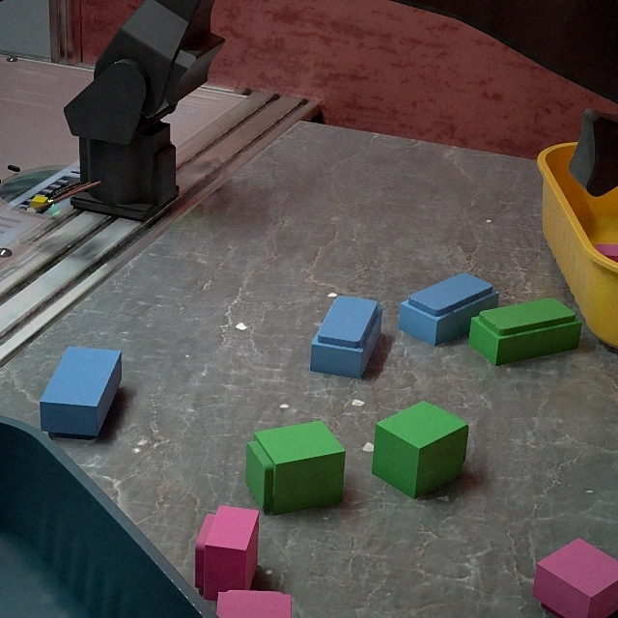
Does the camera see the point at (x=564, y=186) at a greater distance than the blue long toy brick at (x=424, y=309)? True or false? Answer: True
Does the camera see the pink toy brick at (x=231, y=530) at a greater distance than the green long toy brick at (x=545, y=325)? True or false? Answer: False
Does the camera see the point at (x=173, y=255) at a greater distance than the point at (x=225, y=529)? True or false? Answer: True
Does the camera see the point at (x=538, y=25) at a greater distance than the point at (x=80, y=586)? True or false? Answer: False
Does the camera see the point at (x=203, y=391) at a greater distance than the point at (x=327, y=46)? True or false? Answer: False
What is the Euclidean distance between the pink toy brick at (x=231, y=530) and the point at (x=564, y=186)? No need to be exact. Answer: Roughly 0.51m
